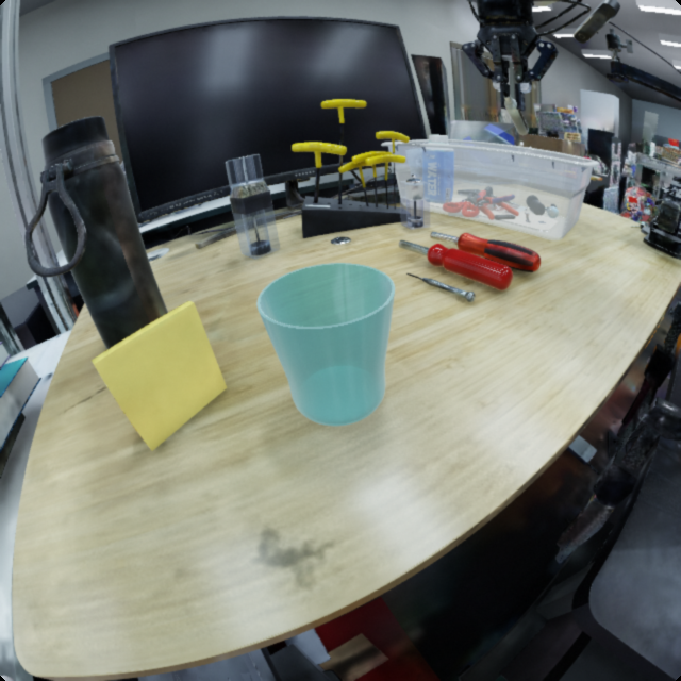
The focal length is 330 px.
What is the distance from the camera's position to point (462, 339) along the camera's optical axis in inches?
10.29

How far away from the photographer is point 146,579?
0.12 metres

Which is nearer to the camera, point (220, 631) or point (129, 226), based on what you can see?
point (220, 631)

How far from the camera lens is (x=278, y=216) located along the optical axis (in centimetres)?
64.1

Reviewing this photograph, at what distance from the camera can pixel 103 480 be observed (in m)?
0.17

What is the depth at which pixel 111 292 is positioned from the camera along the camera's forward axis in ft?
0.81

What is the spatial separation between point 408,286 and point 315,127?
0.51 meters

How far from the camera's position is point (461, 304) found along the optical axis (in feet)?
1.00

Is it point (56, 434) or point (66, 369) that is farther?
point (66, 369)

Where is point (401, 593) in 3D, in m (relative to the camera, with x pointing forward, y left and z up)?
(0.681, -0.162, -0.668)

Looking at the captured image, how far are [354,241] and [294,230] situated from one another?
5.64 inches

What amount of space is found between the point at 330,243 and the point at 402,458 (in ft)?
1.25

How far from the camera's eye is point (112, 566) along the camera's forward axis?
0.400 ft

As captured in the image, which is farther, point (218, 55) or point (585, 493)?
point (585, 493)

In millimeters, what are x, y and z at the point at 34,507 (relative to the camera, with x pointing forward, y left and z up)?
(144, 225, -122)

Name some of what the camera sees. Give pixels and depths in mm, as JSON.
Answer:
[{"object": "black water bottle", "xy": [84, 233], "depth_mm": 185}, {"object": "large yellow hex key", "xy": [295, 147], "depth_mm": 500}, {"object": "yellow sticky note block", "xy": [175, 359], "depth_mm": 195}, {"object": "teal cup", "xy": [322, 353], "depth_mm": 157}, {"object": "black hex key stand", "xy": [361, 215], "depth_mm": 528}]

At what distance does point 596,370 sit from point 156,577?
330 millimetres

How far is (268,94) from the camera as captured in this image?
549mm
